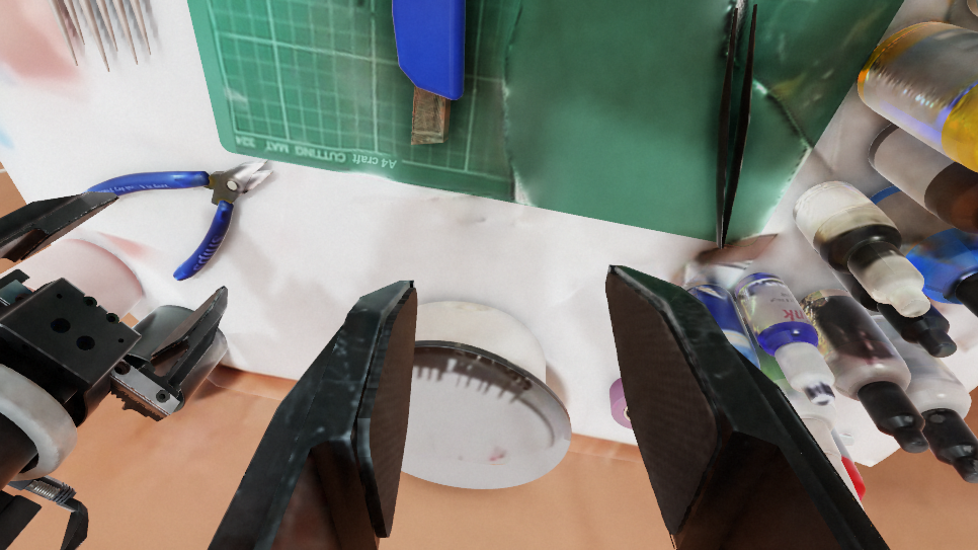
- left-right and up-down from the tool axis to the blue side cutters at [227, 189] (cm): left by 16, then down by 5
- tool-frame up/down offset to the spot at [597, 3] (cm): up by 5
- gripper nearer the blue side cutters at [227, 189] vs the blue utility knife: blue utility knife
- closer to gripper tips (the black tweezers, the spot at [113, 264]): black tweezers
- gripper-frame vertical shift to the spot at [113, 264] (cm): down by 11
